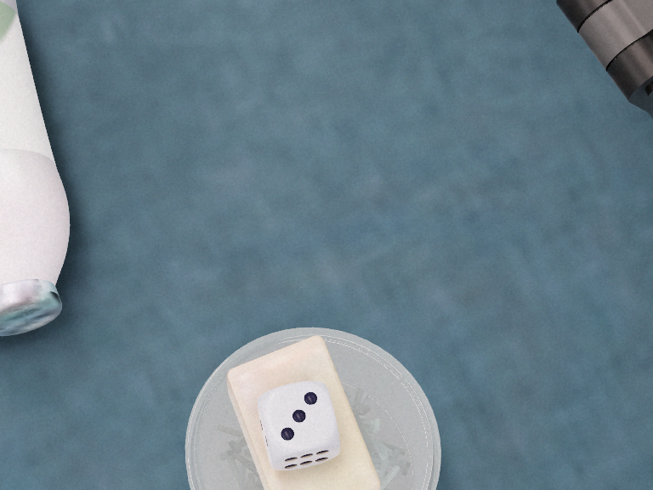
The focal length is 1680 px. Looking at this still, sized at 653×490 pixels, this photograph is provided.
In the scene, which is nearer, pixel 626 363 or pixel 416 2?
pixel 626 363

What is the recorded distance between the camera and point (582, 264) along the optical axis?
476 mm

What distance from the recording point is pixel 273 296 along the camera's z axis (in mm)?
469

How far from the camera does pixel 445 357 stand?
464 mm

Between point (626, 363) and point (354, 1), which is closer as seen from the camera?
point (626, 363)

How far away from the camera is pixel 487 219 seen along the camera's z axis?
480 millimetres

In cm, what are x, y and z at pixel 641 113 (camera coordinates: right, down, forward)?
(9.3, -3.9, 49.4)

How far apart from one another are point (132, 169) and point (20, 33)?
0.05 meters

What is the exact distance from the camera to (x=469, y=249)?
476 mm

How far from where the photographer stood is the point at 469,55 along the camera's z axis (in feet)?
1.64

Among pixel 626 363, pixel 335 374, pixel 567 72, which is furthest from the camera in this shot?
pixel 567 72

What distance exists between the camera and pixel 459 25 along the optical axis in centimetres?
50.3

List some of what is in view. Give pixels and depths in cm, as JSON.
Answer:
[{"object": "white die", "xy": [294, 446], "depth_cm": 39.0}]

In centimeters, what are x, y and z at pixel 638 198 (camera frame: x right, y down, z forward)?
(9.0, -1.3, 48.4)

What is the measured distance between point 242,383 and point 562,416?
0.320ft

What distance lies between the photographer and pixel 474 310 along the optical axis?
18.48 inches

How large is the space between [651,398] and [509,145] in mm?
84

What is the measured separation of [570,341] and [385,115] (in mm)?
86
